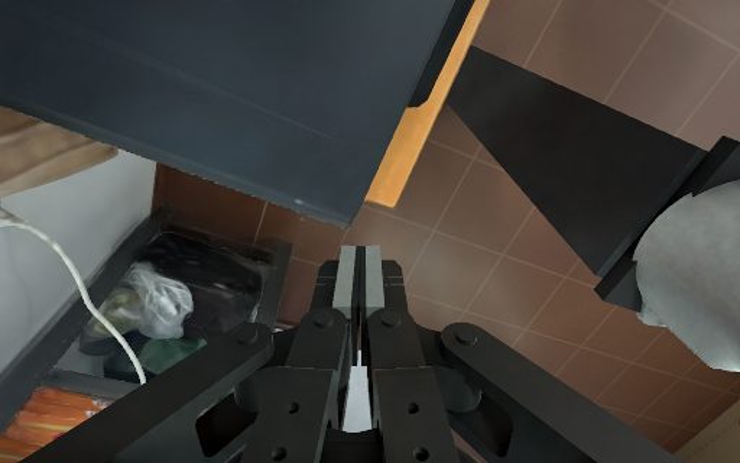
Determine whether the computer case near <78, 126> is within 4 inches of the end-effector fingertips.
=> no
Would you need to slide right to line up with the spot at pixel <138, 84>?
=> no
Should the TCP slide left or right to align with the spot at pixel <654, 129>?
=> right
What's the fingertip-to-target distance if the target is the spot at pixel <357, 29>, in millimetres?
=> around 130 millimetres
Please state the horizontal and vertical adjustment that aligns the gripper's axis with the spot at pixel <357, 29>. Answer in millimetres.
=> left 3 millimetres, up 76 millimetres
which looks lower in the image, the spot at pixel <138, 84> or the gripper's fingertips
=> the gripper's fingertips
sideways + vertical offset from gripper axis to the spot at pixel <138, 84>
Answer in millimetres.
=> left 116 millimetres, up 51 millimetres
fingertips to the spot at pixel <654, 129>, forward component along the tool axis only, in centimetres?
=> around 26.9 centimetres
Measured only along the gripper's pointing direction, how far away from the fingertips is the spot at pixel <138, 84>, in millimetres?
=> around 102 millimetres
